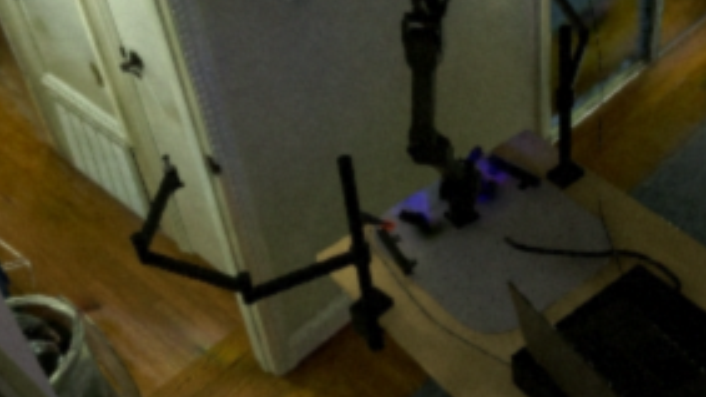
[INFO] larger camera distance the laptop at column 609, row 350 or the surface at column 452, row 183: the surface at column 452, row 183
[INFO] the surface at column 210, row 41 distance to camera: 8 ft
[INFO] distance the laptop at column 609, row 350 to the surface at column 300, row 76: 4 ft
[INFO] measured depth of the surface at column 639, row 275: 7 ft
[INFO] measured depth of the surface at column 562, row 158: 8 ft
[INFO] camera-to-surface at column 300, row 76 distance: 9 ft
[INFO] the surface at column 305, row 51 z-depth: 9 ft
